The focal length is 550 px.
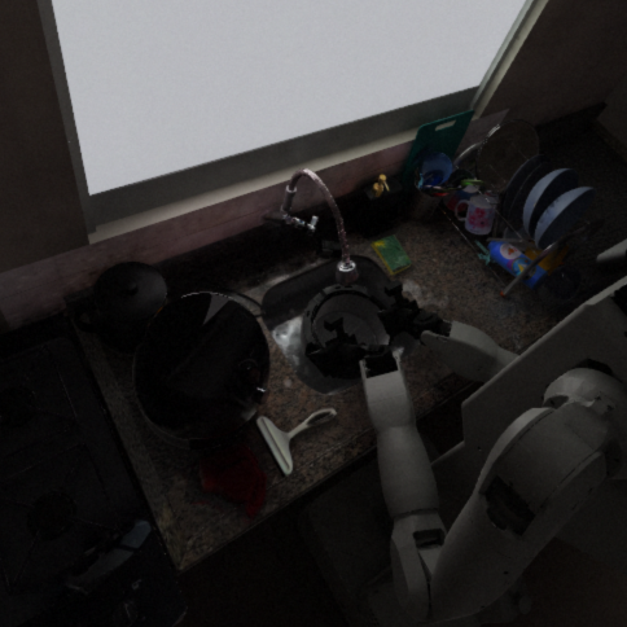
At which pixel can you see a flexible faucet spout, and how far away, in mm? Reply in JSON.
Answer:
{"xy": [345, 277], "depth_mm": 1246}

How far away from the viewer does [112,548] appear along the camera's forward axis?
1047mm

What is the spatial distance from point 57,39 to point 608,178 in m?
1.877

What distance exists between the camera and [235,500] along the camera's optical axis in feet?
3.831

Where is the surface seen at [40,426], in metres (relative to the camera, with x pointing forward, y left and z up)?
(1.113, 0.520, -0.209)

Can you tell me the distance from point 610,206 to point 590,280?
37.7 cm

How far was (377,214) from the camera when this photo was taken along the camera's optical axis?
1547 millimetres

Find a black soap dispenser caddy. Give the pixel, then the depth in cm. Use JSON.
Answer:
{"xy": [369, 215], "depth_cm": 152.6}

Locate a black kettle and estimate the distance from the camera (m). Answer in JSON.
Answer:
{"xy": [137, 301], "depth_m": 1.147}

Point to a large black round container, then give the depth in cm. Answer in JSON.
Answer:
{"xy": [180, 375], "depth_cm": 97.4}

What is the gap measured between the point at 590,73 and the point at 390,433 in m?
1.409

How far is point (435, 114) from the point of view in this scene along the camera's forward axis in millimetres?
1480

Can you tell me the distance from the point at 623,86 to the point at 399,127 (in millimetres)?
1167

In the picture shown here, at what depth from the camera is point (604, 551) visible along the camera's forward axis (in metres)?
0.925

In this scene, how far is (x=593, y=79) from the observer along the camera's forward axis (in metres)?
1.774

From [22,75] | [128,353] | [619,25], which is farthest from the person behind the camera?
[619,25]

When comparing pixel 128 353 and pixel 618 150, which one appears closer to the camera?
pixel 128 353

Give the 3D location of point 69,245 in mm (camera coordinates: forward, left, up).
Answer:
(1083, 474, 138)

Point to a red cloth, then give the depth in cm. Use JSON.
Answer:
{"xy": [248, 487], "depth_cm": 116.9}

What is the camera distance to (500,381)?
0.969 metres

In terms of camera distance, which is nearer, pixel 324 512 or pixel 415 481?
pixel 415 481

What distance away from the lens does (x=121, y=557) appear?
3.425ft
